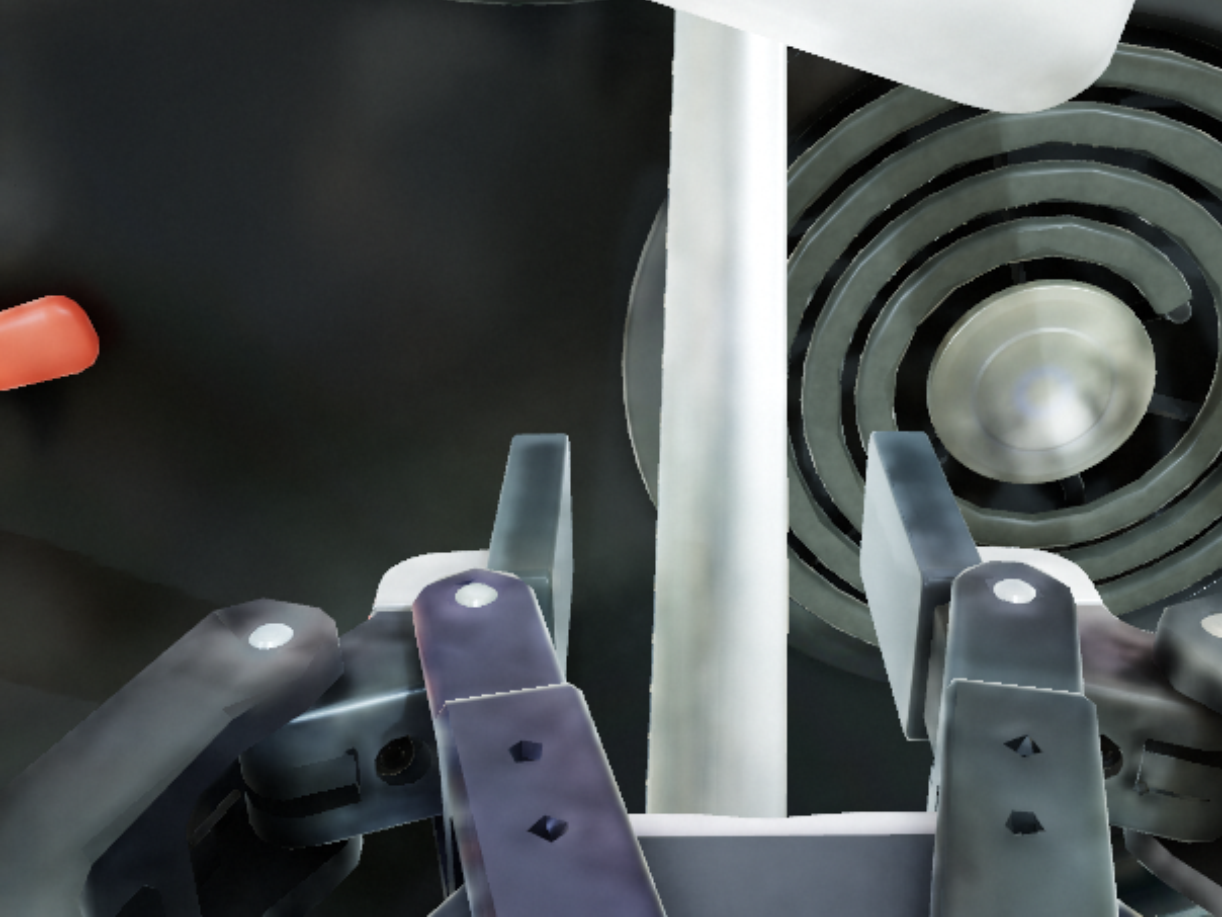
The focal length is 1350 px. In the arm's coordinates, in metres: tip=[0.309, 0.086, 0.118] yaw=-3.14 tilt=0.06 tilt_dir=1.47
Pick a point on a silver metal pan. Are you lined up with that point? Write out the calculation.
Silver metal pan: at (727, 673)
Spot straight below the gripper: (704, 326)
Gap right in the picture ≈ 0.005 m
Gap up in the picture ≈ -0.059 m
Picture right, in the arm's axes = (cos(yaw), sin(yaw)) = (cos(-3.14), sin(-3.14)) = (-1.000, -0.002)
Picture up, in the arm's axes = (-sin(yaw), cos(yaw)) = (0.002, -1.000)
Move = gap right × picture right + gap up × picture up = 0.005 × (-1.000, -0.002) + (-0.059) × (0.002, -1.000) = (-0.005, 0.059) m
Target = tip + move = (0.309, 0.086) + (-0.005, 0.059) = (0.304, 0.145) m
Length of the move = √((-0.005)² + 0.059²) = 0.059 m
Lined up (within 0.02 m)? 0.059 ≥ 0.02, so no
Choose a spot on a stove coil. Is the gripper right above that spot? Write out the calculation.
Stove coil: at (1073, 345)
Spot straight below the gripper: (704, 326)
Gap right in the picture ≈ 0.080 m
Gap up in the picture ≈ -0.027 m
Picture right, in the arm's axes = (cos(yaw), sin(yaw)) = (cos(-3.14), sin(-3.14)) = (-1.000, -0.002)
Picture up, in the arm's axes = (-sin(yaw), cos(yaw)) = (0.002, -1.000)
Move = gap right × picture right + gap up × picture up = 0.080 × (-1.000, -0.002) + (-0.027) × (0.002, -1.000) = (-0.080, 0.027) m
Target = tip + move = (0.309, 0.086) + (-0.080, 0.027) = (0.229, 0.113) m
Length of the move = √((-0.080)² + 0.027²) = 0.084 m
Lined up (within 0.02 m)? 0.084 ≥ 0.02, so no
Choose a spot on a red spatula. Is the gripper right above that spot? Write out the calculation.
Red spatula: at (47, 345)
Spot straight below the gripper: (704, 326)
Gap right in the picture ≈ -0.137 m
Gap up in the picture ≈ -0.029 m
Picture right, in the arm's axes = (cos(yaw), sin(yaw)) = (cos(-3.14), sin(-3.14)) = (-1.000, -0.002)
Picture up, in the arm's axes = (-sin(yaw), cos(yaw)) = (0.002, -1.000)
Move = gap right × picture right + gap up × picture up = -0.137 × (-1.000, -0.002) + (-0.029) × (0.002, -1.000) = (0.137, 0.029) m
Target = tip + move = (0.309, 0.086) + (0.137, 0.029) = (0.446, 0.115) m
Length of the move = √(0.137² + 0.029²) = 0.140 m
Lined up (within 0.02 m)? 0.140 ≥ 0.02, so no
